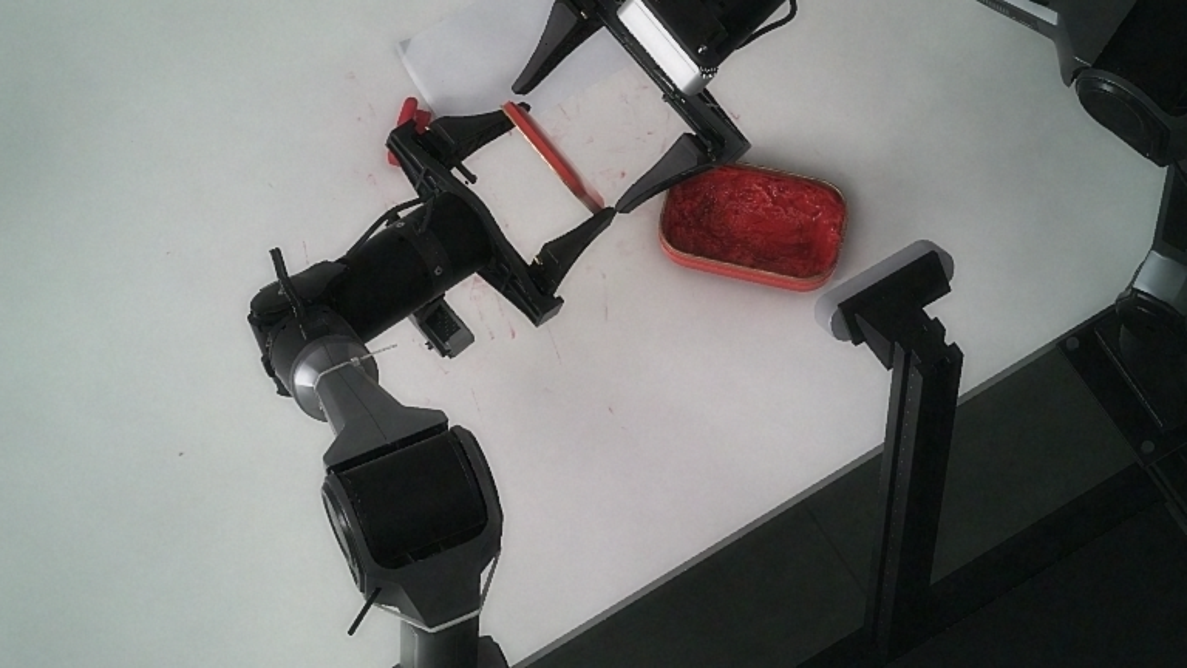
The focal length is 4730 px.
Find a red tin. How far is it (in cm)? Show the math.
Location: (733, 200)
Endpoints: (663, 203), (843, 242)
Apparent size = √((843 − 663)² + (242 − 203)²) = 184 px
Actual size ≈ 13.3 cm
Distance from the camera = focal length × actual size ÷ apparent size = 4730 × 13.3 ÷ 184 = 341.9 cm
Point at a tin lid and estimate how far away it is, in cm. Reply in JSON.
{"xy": [544, 144], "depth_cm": 310.7}
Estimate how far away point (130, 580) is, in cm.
332.2
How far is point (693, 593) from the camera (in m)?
4.109
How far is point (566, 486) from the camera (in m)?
3.345
